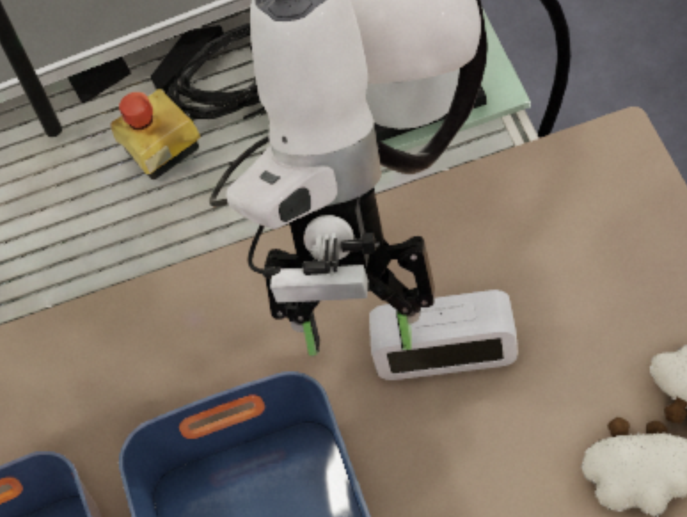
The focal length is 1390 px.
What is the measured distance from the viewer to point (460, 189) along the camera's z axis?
1.472 m

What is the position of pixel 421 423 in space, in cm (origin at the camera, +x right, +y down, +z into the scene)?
(7.5, 15.8, 133.3)

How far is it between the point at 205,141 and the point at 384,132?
23.6 centimetres

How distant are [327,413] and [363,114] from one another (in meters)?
0.306

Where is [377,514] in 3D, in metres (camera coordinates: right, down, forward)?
(0.031, 0.237, 1.290)

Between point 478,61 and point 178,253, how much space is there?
0.519 metres

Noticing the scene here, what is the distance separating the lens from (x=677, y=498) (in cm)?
125.4

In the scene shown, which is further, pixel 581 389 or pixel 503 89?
pixel 503 89

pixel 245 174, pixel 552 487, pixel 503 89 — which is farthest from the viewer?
pixel 503 89

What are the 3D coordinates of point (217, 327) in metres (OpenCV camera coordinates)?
(-0.130, 0.071, 1.428)

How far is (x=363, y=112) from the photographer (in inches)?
44.64

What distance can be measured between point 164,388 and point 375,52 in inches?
17.27

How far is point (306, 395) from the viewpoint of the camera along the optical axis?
1.299 meters

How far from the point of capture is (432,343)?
51.43 inches

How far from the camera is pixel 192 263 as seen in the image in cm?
147.6

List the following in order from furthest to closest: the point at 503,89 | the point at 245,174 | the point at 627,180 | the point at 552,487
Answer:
the point at 503,89 → the point at 627,180 → the point at 552,487 → the point at 245,174

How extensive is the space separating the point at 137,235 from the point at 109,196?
0.074m

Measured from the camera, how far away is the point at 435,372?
1.351m

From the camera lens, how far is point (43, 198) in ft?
5.734

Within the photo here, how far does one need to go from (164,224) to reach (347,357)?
0.408 m

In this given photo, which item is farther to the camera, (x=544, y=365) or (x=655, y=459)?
(x=544, y=365)

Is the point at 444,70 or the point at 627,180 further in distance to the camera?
the point at 627,180

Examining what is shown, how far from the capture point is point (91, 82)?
1.834 m
